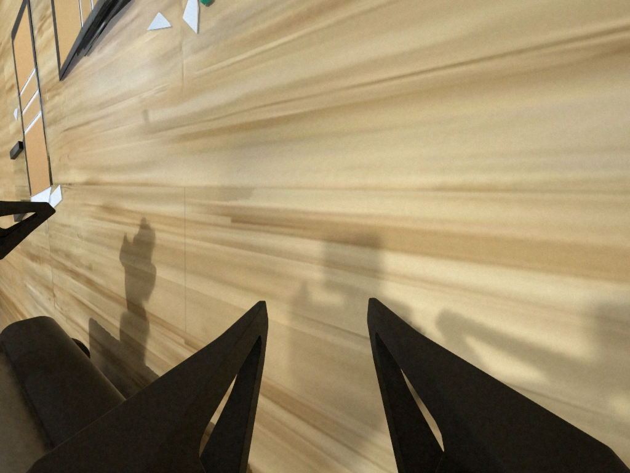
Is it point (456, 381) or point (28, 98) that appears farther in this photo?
point (28, 98)

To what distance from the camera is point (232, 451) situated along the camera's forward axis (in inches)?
3.00

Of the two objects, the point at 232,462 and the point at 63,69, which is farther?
the point at 63,69

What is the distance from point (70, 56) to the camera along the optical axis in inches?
17.57

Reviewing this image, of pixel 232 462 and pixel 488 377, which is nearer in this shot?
pixel 488 377

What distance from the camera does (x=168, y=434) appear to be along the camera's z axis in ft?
0.137

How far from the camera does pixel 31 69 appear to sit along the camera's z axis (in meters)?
0.608

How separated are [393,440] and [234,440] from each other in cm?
5.3

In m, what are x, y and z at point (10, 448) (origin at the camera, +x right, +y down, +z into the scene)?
(-0.304, 0.211, 0.241)

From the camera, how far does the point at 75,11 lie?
0.411 m

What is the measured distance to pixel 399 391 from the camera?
86mm

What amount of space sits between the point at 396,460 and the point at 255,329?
0.210ft

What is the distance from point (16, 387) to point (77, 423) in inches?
6.16

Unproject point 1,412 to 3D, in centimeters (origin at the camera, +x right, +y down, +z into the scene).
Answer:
(-35.9, 20.1, 27.7)

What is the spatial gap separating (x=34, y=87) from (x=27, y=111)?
0.318 ft

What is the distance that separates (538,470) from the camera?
34mm

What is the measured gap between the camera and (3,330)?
42.0cm
